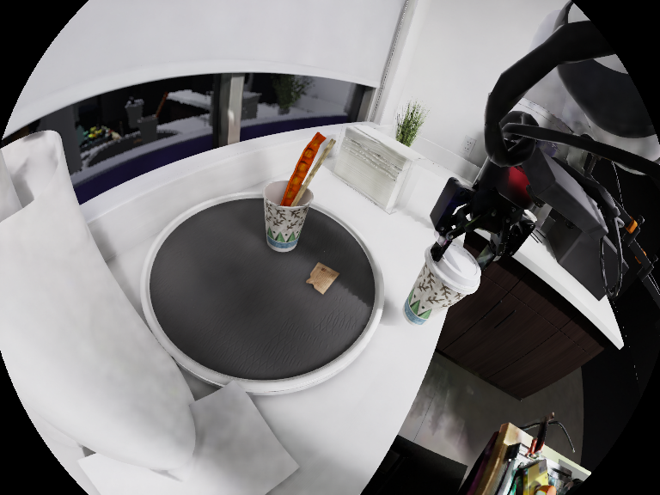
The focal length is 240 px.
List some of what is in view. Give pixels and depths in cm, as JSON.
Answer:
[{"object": "clear napkin holder", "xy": [407, 177], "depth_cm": 60.0}, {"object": "orange packet", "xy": [288, 201], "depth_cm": 42.6}, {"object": "cup lid", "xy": [465, 277], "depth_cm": 25.9}, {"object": "paper cup", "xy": [426, 299], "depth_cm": 30.3}, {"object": "white paper towel roll", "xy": [99, 364], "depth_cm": 9.4}, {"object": "grey round turntable", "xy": [223, 255], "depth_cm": 40.5}]

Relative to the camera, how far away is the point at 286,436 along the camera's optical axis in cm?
23.3

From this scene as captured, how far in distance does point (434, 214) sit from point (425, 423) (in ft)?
4.190

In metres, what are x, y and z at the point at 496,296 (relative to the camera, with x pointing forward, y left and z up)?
(0.937, -0.800, -0.234)

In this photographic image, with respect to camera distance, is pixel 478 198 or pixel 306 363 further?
pixel 306 363

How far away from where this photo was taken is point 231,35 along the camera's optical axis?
356 mm

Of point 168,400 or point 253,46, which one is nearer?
point 168,400

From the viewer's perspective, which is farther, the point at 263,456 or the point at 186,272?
the point at 186,272

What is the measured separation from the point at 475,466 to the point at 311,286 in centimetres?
56.8

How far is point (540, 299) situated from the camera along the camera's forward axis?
79.5cm

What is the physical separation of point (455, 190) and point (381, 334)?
270mm

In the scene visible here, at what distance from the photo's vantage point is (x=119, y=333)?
0.406 feet

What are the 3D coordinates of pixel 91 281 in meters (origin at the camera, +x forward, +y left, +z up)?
(0.103, 0.163, -0.023)

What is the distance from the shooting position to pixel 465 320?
3.610 ft

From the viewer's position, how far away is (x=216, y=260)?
1.289ft

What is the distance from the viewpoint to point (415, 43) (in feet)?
3.069

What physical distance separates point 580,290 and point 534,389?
816 mm

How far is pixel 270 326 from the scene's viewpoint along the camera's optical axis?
13.02 inches
